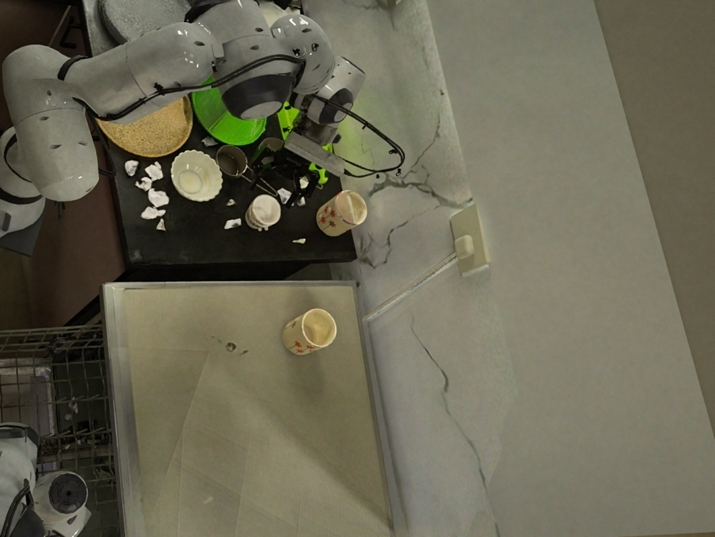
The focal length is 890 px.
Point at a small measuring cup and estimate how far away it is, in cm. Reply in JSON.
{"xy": [224, 159], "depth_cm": 197.6}
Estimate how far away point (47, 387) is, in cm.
226.9
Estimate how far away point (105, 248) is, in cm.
193.6
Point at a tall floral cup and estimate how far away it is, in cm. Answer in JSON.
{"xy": [330, 219], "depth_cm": 201.1}
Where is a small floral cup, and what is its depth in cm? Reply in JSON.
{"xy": [265, 206], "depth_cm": 195.8}
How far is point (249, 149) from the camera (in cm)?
202.0
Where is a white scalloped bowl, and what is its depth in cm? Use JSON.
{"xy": [198, 185], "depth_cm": 191.7}
